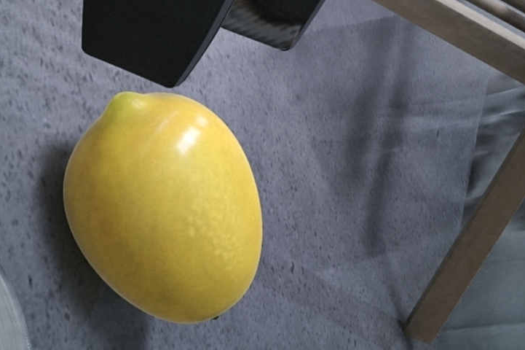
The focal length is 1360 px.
1. Is the yellow lemon small enough across to fit a 4 cm opening?
(A) No
(B) Yes
A
